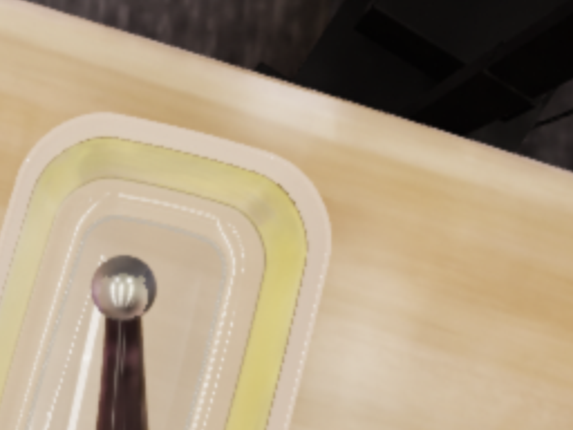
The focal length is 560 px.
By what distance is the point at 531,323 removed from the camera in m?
0.307

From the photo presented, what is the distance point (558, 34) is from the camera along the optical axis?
0.810 metres

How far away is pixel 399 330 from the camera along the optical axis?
288 mm

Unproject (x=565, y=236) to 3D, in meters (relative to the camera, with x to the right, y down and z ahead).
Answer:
(0.116, 0.016, 0.319)

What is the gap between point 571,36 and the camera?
0.805m

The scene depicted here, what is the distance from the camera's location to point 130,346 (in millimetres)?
75

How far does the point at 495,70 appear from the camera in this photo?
35.54 inches

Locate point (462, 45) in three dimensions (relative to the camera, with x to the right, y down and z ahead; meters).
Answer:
(0.272, -0.286, 1.264)

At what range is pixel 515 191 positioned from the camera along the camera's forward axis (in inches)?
12.43

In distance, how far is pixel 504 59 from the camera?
87.9 cm

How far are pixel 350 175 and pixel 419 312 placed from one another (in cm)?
7.1

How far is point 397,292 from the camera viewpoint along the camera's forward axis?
0.290 m

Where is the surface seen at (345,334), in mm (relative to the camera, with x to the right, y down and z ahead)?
(22, 58, 280)
